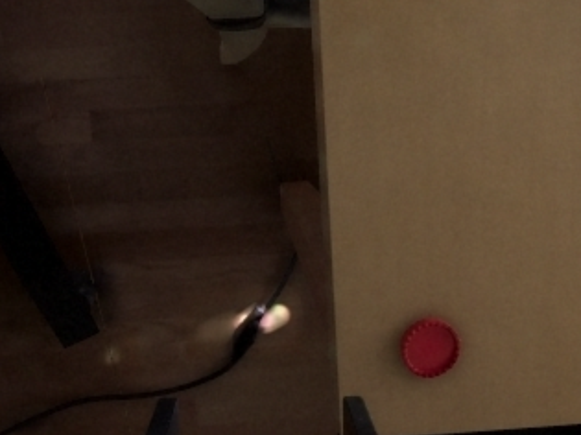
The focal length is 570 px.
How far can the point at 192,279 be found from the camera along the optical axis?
1070 mm

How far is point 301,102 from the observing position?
3.370 feet

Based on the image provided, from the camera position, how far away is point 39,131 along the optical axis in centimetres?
100.0

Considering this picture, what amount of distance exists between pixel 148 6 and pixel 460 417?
2.882 ft

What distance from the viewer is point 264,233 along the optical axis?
106.5 centimetres

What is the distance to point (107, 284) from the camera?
1.059 m

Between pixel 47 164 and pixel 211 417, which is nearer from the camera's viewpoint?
pixel 47 164

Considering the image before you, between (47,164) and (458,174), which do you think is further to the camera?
(47,164)

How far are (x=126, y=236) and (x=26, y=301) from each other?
229 mm

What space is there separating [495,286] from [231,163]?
29.95 inches

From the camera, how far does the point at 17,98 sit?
0.987 metres

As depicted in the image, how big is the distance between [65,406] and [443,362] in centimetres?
96.2

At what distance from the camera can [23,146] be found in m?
1.002

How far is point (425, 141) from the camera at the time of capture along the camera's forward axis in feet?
1.003

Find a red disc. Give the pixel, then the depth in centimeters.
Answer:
(438, 340), 32.2 centimeters

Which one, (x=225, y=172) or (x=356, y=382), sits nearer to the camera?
(x=356, y=382)

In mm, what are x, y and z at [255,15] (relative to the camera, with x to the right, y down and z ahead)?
(-35, -194, 535)

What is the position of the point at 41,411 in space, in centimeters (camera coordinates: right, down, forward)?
(-48.8, 37.8, 109.3)
